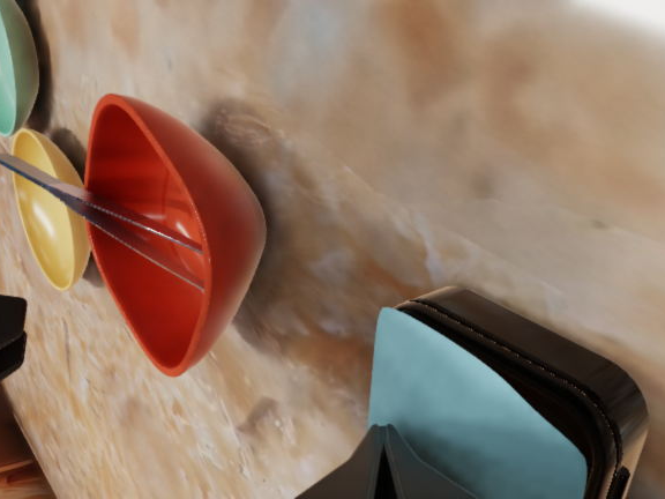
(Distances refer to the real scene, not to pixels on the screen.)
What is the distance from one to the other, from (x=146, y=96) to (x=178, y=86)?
0.105ft

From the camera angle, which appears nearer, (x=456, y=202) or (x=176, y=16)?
(x=456, y=202)

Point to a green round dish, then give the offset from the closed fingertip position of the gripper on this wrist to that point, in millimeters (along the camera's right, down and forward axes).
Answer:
(0, 92), offset (-233, -155, 268)

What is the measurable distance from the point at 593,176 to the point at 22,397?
68.4 centimetres

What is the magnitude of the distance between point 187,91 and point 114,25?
0.068m

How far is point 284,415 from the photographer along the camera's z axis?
0.254 metres

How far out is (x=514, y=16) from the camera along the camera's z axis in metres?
0.134

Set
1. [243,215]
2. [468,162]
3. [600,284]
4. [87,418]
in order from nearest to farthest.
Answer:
[600,284] → [468,162] → [243,215] → [87,418]

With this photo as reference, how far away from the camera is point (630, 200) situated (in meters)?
0.123

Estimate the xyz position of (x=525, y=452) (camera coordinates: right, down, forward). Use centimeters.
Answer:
(4.2, 4.4, 13.0)

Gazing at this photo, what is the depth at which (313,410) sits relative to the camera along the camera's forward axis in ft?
0.773

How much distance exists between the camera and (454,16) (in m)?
0.146

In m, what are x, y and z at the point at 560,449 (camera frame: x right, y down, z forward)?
(0.046, 0.041, 0.122)

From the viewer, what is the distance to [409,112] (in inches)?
6.44

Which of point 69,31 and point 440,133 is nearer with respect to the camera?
point 440,133

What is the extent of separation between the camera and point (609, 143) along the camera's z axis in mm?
124

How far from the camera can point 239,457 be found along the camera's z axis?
0.972 ft

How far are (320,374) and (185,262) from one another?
0.273ft

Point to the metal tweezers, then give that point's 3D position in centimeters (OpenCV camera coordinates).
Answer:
[96,214], at (-9.4, -1.4, 25.1)
